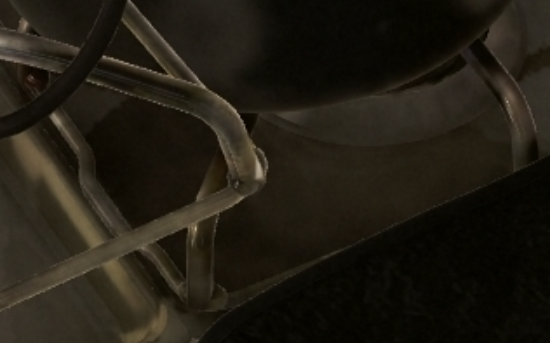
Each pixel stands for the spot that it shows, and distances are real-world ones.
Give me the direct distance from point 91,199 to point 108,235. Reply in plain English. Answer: Looks like 13 millimeters.
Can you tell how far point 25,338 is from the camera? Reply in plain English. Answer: Estimated at 1060 millimeters.
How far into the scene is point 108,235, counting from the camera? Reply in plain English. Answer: It's about 1058 millimeters away.
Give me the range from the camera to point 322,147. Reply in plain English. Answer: 1110 millimeters from the camera.
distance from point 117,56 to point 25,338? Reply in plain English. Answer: approx 93 millimeters
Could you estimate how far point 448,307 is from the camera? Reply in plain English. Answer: About 1023 millimeters from the camera.
